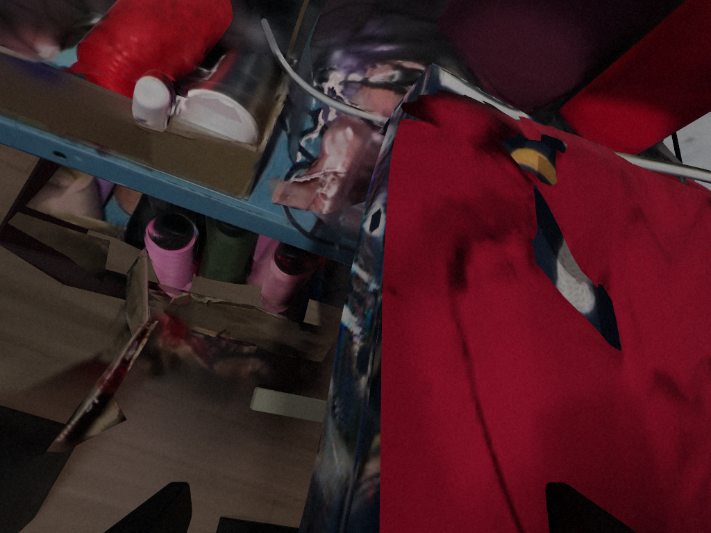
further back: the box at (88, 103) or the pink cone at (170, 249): The pink cone.
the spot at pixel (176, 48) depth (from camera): 219 mm.
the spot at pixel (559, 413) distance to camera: 95 mm.
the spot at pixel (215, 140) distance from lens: 220 mm.
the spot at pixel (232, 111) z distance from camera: 223 mm.
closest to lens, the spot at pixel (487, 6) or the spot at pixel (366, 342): The spot at pixel (366, 342).
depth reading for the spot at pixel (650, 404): 112 mm.
